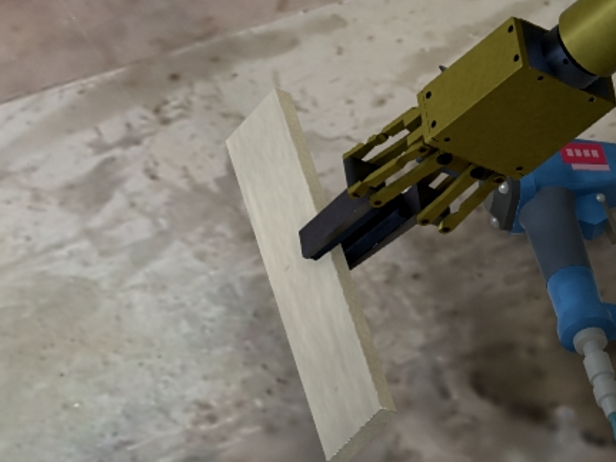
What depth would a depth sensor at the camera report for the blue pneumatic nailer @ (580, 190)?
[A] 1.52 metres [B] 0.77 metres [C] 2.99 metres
C
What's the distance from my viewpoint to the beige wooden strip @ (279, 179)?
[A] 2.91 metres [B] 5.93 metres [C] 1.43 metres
A
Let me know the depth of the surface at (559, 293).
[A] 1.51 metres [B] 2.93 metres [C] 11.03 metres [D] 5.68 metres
B
